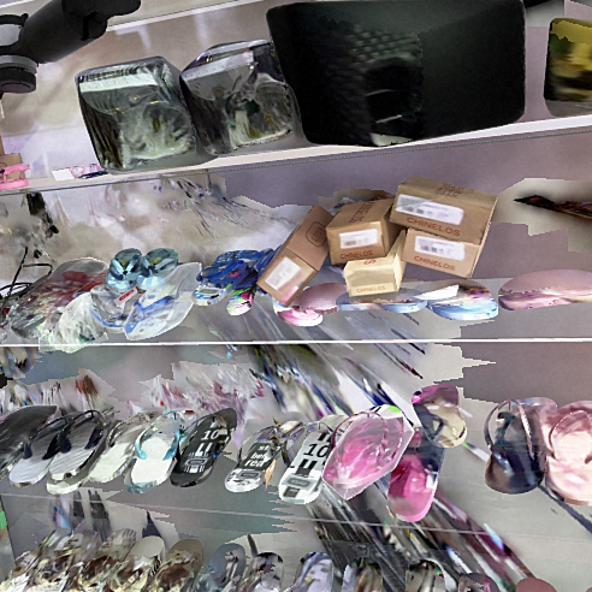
**What distance separates the white flip flop at (157, 471) from the camera? No need to be exact.**
Roughly 1.13 meters.

**What distance separates the black container at (395, 67) from the camera? No need to be exact.**
Roughly 0.79 meters.

**What distance separates pixel (466, 9) from the camera? No need to be exact.**
Roughly 0.83 meters.

**What distance separates the black flip flop at (185, 473) from the camera? No need to be exact.**
Roughly 1.12 meters.

**What distance separates the dark glossy package at (155, 118) from the camera? No need to be exact.**
Roughly 0.92 meters.

